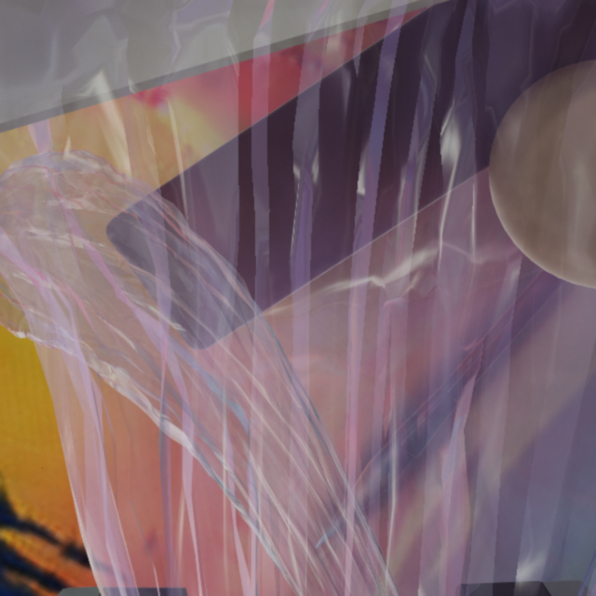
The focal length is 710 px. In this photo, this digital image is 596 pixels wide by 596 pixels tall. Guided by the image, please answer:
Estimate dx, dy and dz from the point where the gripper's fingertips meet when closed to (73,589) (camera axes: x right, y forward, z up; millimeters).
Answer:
(-30, -6, 8)

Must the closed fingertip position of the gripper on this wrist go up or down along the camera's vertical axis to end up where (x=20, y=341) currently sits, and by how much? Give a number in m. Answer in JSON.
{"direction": "up", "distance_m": 0.027}

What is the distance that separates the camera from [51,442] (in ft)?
0.814

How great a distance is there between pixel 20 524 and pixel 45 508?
0.43 inches

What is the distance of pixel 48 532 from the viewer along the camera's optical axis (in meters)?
0.252

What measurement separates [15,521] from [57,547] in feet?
0.056

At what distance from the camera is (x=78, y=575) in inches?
9.97

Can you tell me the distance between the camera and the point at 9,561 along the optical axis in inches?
9.95

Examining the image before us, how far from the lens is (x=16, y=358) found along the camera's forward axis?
0.245m

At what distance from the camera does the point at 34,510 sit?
251 mm

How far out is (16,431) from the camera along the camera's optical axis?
0.248 meters

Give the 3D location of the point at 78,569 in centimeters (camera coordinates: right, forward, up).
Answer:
(-7.8, 25.3, -9.7)

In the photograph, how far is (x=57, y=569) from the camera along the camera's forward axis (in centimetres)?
25.3

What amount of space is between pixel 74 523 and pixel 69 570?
0.057 ft

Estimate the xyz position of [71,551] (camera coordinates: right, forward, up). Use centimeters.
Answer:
(-8.1, 25.2, -9.0)

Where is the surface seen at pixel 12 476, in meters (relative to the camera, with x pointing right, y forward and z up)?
(-0.100, 0.249, -0.063)

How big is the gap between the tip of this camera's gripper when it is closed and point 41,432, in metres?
0.183

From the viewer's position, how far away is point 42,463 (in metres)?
0.249
